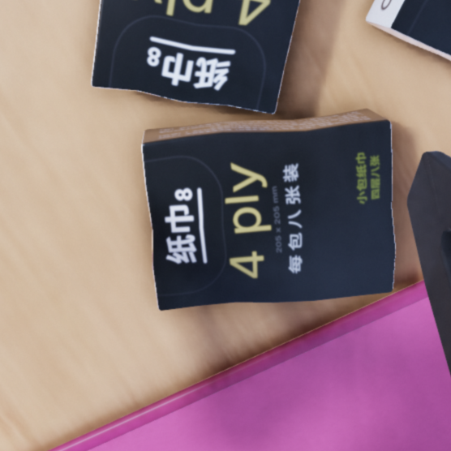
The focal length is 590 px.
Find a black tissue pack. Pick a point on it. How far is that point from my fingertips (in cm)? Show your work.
Where the fingertips would meet: at (179, 182), depth ~ 11.5 cm
Black tissue pack: at (290, 181), depth ~ 14.9 cm
Forward = object depth - fingertip depth = 14.9 - 11.5 = 3.4 cm
Right of the fingertips ~ 3.0 cm
Down from the fingertips ~ 0.2 cm
Distance = sqrt(forward**2 + right**2 + down**2) = sqrt(3.4**2 + 3.0**2 + 0.2**2) = 4.5 cm
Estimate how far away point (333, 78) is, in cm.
16.4
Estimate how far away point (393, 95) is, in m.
0.165
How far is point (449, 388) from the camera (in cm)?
18.4
